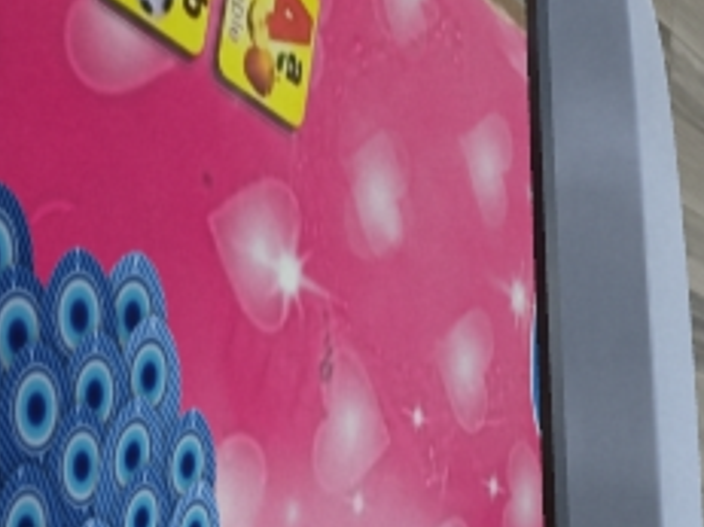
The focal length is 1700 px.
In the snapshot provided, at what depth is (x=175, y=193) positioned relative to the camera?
27.9 centimetres

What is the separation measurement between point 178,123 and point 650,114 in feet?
0.60

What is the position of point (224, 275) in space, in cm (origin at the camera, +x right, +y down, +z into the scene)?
(-2.1, 0.2, 29.0)

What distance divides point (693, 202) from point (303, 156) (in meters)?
1.09

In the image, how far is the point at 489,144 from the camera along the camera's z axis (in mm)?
379

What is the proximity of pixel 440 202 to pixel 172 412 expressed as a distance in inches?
3.98

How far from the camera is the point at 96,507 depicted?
25.9 centimetres

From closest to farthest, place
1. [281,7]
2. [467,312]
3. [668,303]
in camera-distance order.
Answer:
[668,303] → [281,7] → [467,312]

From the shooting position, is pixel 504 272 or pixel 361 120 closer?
pixel 361 120

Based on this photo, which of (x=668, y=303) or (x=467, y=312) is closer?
(x=668, y=303)

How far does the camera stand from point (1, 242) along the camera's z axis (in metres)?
0.24

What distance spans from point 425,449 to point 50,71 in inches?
5.03

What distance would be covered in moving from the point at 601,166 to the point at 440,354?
0.849ft

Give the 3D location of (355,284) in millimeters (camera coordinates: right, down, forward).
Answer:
(1, 4, 326)

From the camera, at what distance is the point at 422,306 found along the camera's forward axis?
1.145ft

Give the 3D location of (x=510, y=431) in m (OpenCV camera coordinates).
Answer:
(0.036, 0.038, 0.383)

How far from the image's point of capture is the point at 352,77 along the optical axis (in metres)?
0.33

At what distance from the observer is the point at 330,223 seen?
32.0 cm

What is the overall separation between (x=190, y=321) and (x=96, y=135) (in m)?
0.04

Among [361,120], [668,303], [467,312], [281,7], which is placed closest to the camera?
[668,303]

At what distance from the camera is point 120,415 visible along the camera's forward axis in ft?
0.87

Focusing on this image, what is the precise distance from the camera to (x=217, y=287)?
28.8 cm
